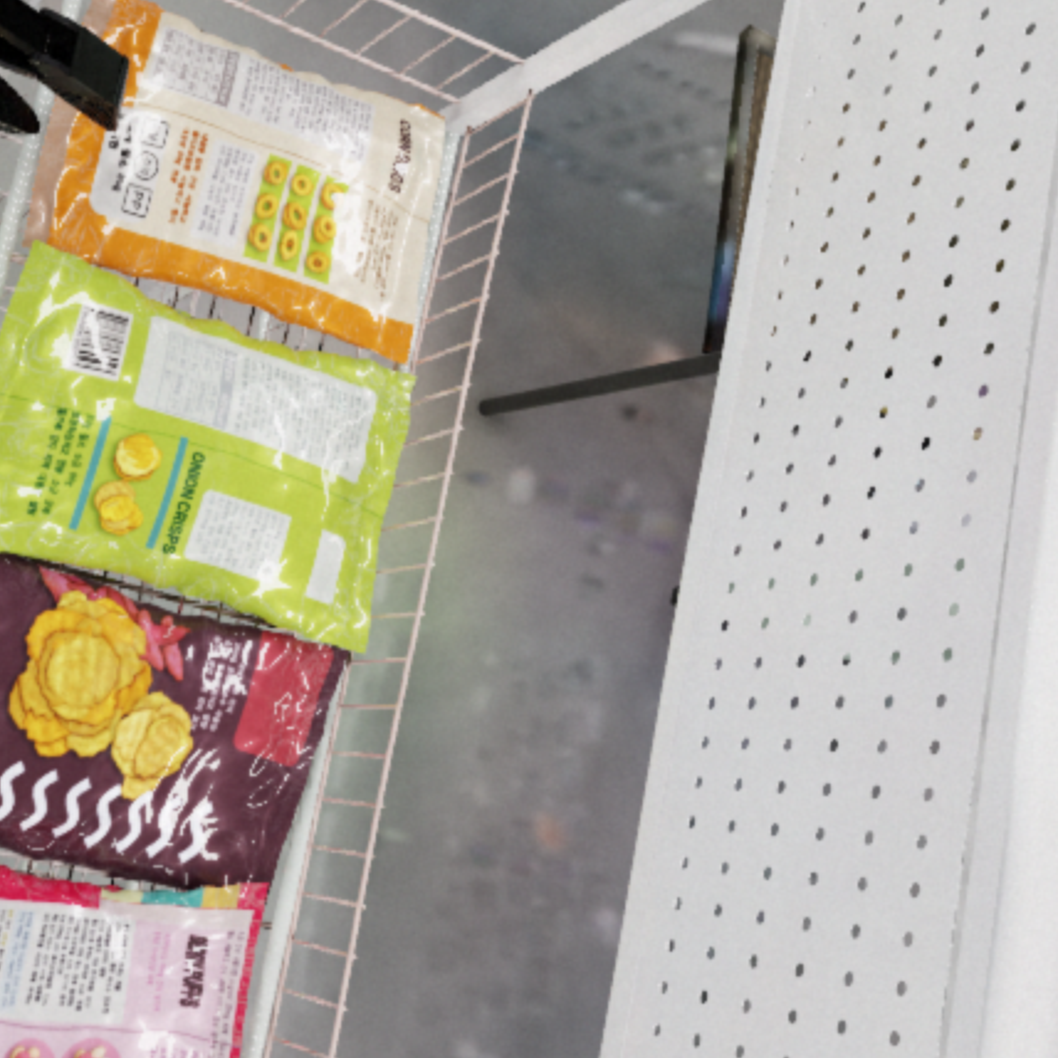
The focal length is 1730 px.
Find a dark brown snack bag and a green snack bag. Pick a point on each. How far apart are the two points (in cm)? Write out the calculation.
Dark brown snack bag: at (63, 757), depth ~ 88.8 cm
Green snack bag: at (221, 448), depth ~ 92.8 cm
Offset in the image plane ~ 17.6 cm
Depth offset = 92.8 - 88.8 = 4.0 cm
Distance = sqrt(offset in the image plane**2 + depth offset**2) = sqrt(17.6**2 + 4.0**2) = 18.0 cm
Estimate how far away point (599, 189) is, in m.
2.21
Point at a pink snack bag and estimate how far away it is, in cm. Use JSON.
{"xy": [65, 1051], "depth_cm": 86.5}
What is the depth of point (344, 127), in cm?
100.3
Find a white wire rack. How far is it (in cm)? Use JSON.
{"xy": [1007, 537], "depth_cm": 59.2}
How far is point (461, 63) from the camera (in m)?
2.13
